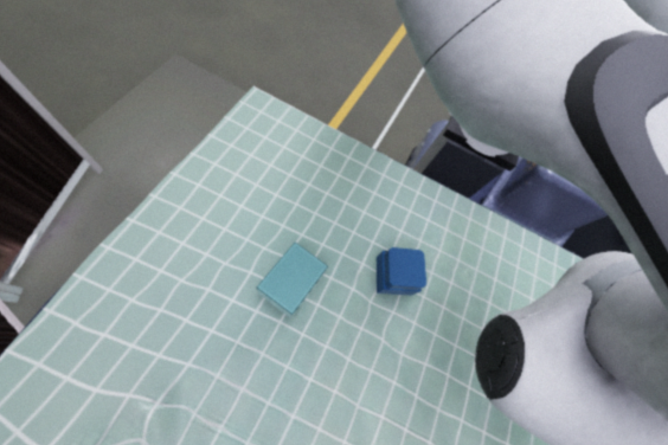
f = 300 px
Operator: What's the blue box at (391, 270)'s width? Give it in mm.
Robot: 79 mm
